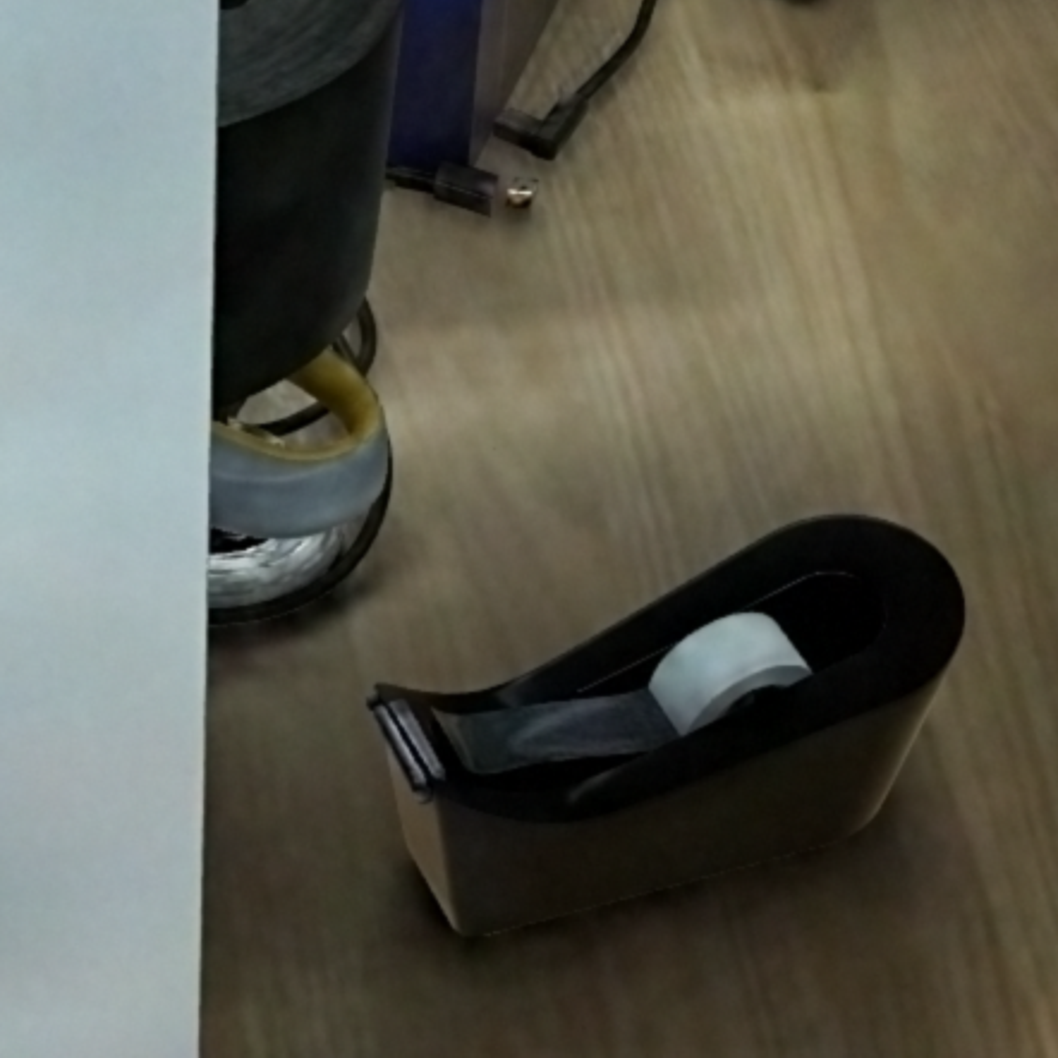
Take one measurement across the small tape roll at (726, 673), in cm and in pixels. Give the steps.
True size ≈ 9.6 cm
Edges: (457, 756), (797, 649)
Size in pixels = sqrt((797 - 457)^2 + (756 - 649)^2) = 356 px
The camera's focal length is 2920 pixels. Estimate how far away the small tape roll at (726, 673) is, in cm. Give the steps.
Depth = focal length * true size / size in pixels = 2920 * 9.6 / 356 = 78.7 cm
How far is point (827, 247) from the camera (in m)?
0.965
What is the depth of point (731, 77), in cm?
102.8
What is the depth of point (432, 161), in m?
0.978
